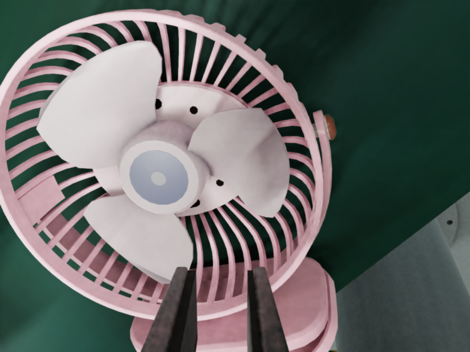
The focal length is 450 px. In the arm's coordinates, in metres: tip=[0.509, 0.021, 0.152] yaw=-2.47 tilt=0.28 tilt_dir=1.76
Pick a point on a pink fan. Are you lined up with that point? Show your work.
Pink fan: at (136, 134)
Where the gripper would land: (246, 195)
Offset right in the image ~ -0.055 m
Offset up in the image ~ 0.034 m
Image right, in the arm's axes = (cos(yaw), sin(yaw)) = (cos(-2.47), sin(-2.47)) = (-0.783, -0.622)
Image up, in the arm's axes = (-sin(yaw), cos(yaw)) = (0.622, -0.783)
Move = offset right * image right + offset up * image up = -0.055 * (-0.783, -0.622) + 0.034 * (0.622, -0.783) = (0.064, 0.008) m
New position = tip + move = (0.509, 0.021) + (0.064, 0.008) = (0.573, 0.029) m
Length of the move = sqrt(0.064**2 + 0.008**2) = 0.064 m
Lined up (within 0.02 m)? 0.064 >= 0.02, so no
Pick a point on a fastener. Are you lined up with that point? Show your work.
Fastener: at (333, 133)
Where the gripper would land: (246, 195)
Offset right in the image ~ 0.041 m
Offset up in the image ~ 0.040 m
Image right, in the arm's axes = (cos(yaw), sin(yaw)) = (cos(-2.47), sin(-2.47)) = (-0.783, -0.622)
Image up, in the arm's axes = (-sin(yaw), cos(yaw)) = (0.622, -0.783)
Move = offset right * image right + offset up * image up = 0.041 * (-0.783, -0.622) + 0.040 * (0.622, -0.783) = (-0.007, -0.057) m
New position = tip + move = (0.509, 0.021) + (-0.007, -0.057) = (0.502, -0.036) m
Length of the move = sqrt((-0.007)**2 + (-0.057)**2) = 0.057 m
Lined up (within 0.02 m)? 0.057 >= 0.02, so no
